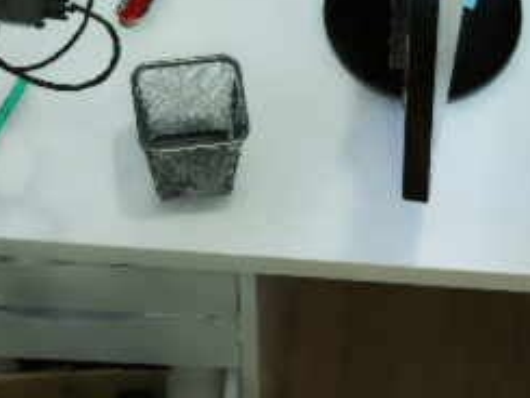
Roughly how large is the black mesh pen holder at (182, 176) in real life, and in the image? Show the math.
Physical size ≈ 13.3 cm
Edges: (183, 58), (202, 198)
Apparent size = √((202 - 183)² + (198 - 58)²) = 141 px
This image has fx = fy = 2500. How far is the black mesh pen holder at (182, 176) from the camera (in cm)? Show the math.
Depth = focal length · physical size / apparent size = 2500 · 13.3 / 141 = 235.8 cm
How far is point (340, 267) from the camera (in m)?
2.28
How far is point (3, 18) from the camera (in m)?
2.02
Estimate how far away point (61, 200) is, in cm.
228.6
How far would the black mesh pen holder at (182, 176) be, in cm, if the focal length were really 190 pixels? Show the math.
Depth = focal length · physical size / apparent size = 190 · 13.3 / 141 = 17.9 cm
